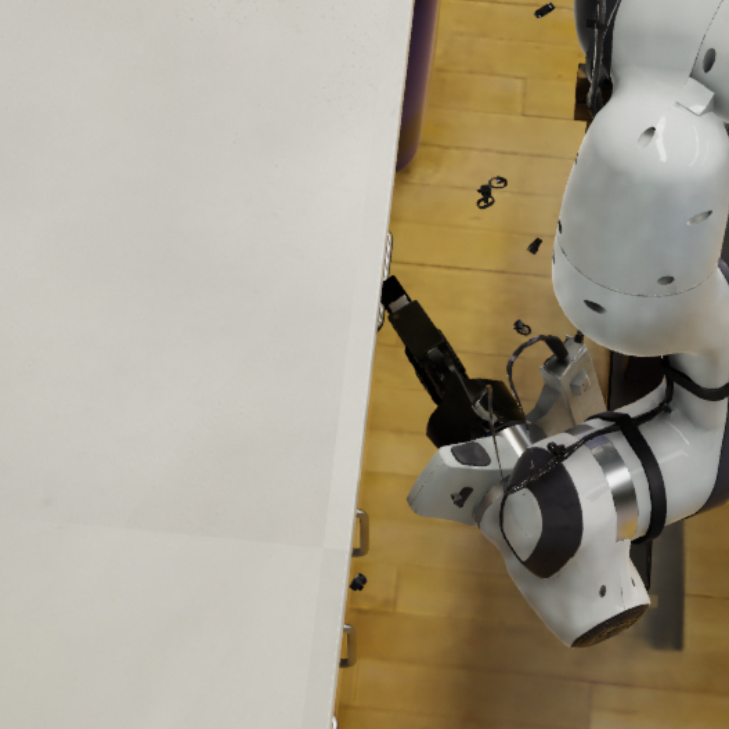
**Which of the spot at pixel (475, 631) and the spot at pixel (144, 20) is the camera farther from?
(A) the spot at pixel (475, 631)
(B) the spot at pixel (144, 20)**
(A)

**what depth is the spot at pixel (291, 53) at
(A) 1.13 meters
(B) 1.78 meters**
(B)

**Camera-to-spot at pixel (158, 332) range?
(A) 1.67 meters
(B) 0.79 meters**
(A)

